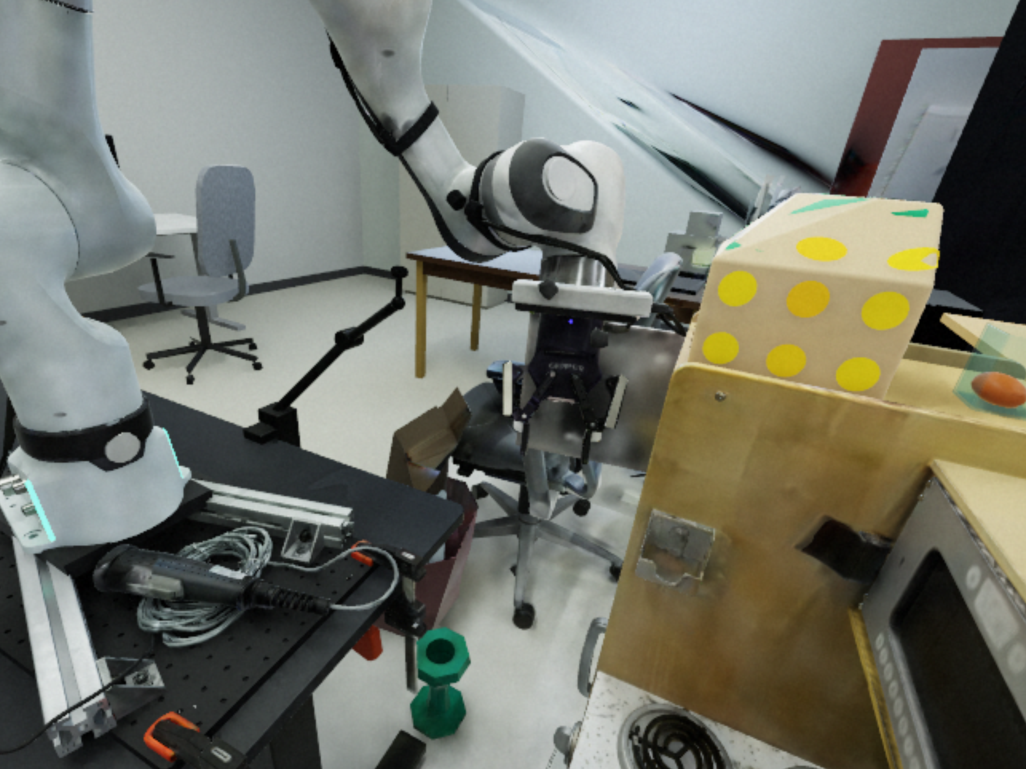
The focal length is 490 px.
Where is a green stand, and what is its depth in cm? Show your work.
Position in the image: (442, 720)
Edges: (435, 738), (445, 627)
Apparent span = √((445 − 435)² + (738 − 627)²) = 111 px
Real span ≈ 25.0 cm
Depth = focal length × real span / apparent span = 490 × 25.0 / 111 = 110.4 cm
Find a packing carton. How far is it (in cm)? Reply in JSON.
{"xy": [417, 463], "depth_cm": 118.5}
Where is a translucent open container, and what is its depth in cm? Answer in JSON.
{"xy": [1001, 374], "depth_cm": 46.5}
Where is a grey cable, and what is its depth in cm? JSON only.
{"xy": [224, 540], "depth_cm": 62.4}
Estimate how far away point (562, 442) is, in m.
0.842
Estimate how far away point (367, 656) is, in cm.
72.2
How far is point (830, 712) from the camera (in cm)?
56.5
